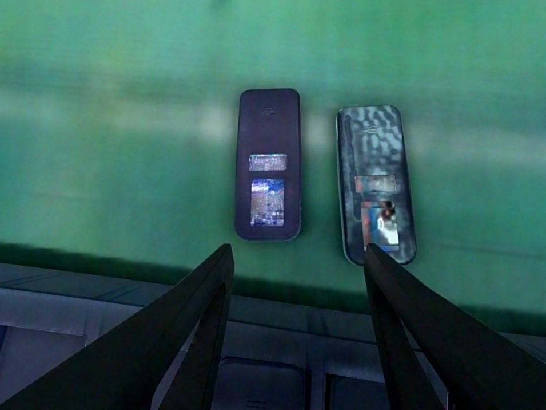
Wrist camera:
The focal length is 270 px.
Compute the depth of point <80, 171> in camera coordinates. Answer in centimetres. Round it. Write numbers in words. twenty-three centimetres
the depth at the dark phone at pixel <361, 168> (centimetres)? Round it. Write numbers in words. nineteen centimetres
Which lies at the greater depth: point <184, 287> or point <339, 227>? point <339, 227>
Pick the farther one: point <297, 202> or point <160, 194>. point <160, 194>
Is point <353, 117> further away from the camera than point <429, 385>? yes
